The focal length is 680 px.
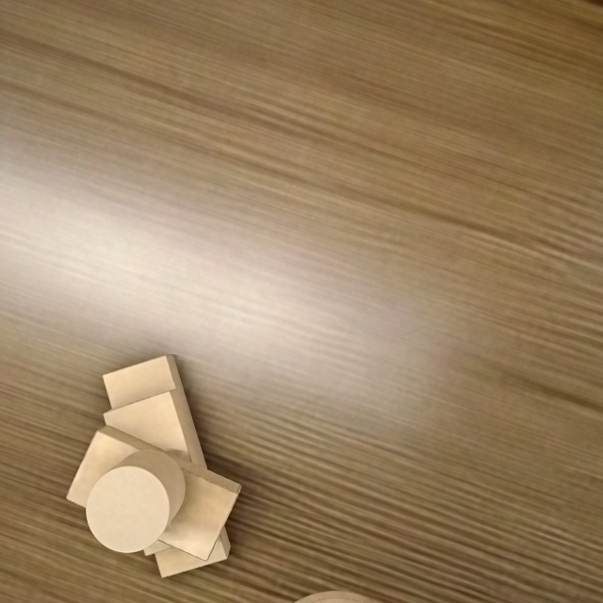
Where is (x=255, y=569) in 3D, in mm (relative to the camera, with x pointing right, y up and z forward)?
(-21, -121, 308)

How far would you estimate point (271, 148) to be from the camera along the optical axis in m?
0.314

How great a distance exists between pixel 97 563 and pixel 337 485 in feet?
0.374

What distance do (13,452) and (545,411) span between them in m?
0.242

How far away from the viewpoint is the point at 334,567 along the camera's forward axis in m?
0.308

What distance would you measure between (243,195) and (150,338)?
7.8cm

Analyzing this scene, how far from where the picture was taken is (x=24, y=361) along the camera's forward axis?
0.312m

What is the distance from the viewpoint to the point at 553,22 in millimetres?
315

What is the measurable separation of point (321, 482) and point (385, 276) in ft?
0.321

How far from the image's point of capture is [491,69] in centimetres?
31.5

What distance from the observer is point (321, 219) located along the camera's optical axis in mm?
313

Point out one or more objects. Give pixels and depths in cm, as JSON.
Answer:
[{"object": "wooden cylinder", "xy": [122, 502], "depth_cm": 23.4}]

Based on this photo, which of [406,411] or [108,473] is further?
[406,411]

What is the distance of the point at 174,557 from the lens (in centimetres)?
29.4

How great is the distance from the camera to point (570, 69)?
31.5 centimetres

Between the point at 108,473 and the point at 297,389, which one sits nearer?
the point at 108,473

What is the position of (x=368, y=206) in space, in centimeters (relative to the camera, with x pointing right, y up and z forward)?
(3.1, 4.3, 31.3)
